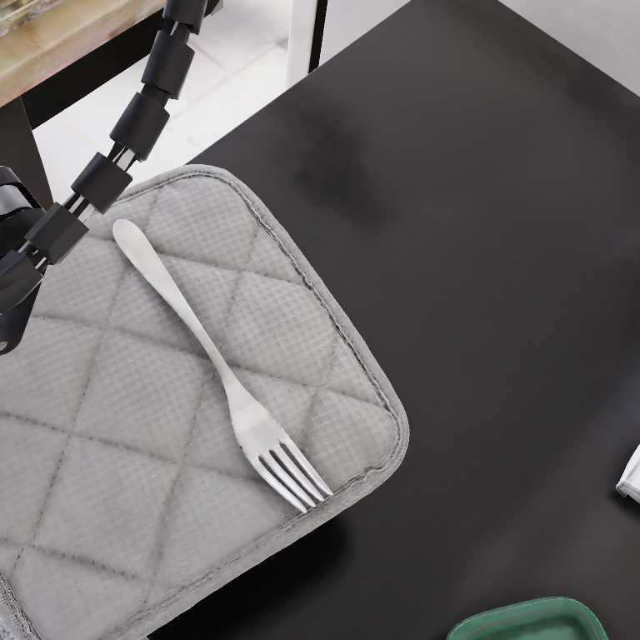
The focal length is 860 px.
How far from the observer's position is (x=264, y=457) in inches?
15.77

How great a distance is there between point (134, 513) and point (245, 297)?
121mm

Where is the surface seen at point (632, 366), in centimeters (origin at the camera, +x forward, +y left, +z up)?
(58.2, -21.1, -3.1)

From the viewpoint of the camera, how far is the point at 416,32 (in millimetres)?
713

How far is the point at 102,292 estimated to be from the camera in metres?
0.430

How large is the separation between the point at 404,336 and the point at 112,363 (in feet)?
0.739

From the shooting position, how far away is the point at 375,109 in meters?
0.669

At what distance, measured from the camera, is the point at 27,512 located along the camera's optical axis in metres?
0.376

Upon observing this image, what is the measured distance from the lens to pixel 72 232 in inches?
8.21

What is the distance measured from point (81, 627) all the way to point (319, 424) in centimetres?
13.9

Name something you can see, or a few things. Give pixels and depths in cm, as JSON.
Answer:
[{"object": "silver fork", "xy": [254, 417], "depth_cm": 41.0}]

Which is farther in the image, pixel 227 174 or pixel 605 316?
pixel 605 316

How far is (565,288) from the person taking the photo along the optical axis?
0.607 meters

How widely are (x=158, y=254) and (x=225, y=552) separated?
0.511ft

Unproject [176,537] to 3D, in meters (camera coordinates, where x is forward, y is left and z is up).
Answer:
(0.385, 0.064, -0.097)

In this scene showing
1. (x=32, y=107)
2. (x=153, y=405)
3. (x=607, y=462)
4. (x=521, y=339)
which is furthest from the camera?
(x=32, y=107)

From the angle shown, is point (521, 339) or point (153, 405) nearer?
point (153, 405)

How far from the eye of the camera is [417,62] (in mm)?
698
